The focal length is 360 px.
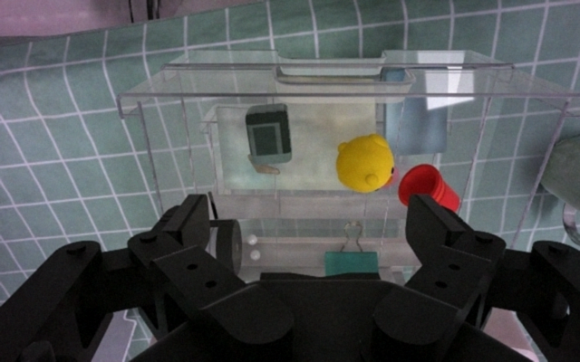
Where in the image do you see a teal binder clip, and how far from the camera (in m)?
[367,260], 0.257 m

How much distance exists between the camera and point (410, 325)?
6.2cm

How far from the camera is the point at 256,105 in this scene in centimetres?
20.4

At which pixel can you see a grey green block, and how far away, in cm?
(278,142), 19.9 cm

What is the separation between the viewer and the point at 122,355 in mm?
443

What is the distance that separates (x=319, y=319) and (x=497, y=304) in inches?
2.51

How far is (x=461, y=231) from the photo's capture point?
0.375ft

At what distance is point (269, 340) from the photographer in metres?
0.058

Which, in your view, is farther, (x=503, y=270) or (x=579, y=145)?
(x=579, y=145)

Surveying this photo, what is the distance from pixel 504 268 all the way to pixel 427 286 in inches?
1.61

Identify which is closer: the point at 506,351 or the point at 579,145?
the point at 506,351

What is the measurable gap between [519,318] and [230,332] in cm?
9.5

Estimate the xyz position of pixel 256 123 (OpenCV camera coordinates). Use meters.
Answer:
(-0.018, -0.031, 0.194)

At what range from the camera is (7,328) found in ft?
0.234

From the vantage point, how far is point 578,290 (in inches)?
3.29

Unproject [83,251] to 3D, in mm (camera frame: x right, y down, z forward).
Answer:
(-58, 20, 100)

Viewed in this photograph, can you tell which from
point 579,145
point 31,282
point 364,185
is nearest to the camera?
point 31,282

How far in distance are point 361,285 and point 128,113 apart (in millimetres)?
137

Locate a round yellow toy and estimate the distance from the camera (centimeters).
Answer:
(375,159), 19.7 centimeters

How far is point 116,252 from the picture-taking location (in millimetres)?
110
